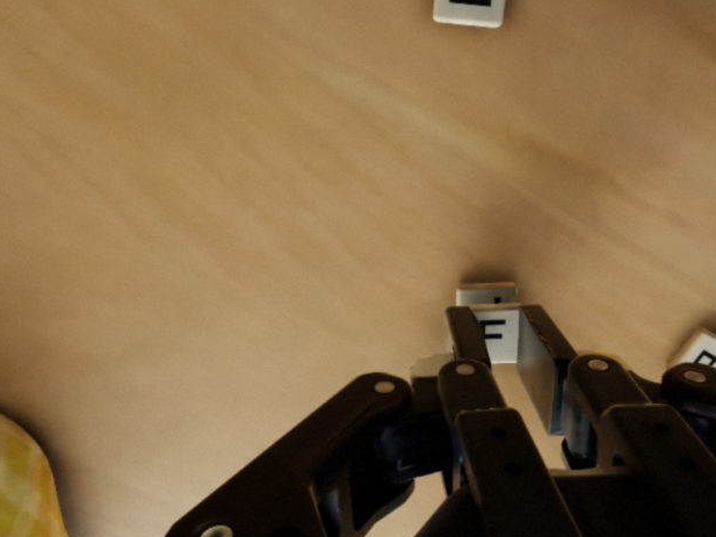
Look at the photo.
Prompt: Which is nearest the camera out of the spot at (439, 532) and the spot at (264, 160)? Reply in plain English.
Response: The spot at (439, 532) is in front.

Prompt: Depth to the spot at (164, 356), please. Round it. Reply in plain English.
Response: The depth is 19 centimeters.

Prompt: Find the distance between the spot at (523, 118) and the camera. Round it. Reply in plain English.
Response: About 16 centimeters from the camera.

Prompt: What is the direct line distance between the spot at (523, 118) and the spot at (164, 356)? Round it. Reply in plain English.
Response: Somewhere around 14 centimeters.

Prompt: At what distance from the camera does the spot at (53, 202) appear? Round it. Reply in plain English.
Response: Around 17 centimeters.

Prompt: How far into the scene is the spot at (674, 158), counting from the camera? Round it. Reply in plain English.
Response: It's 16 centimeters away.

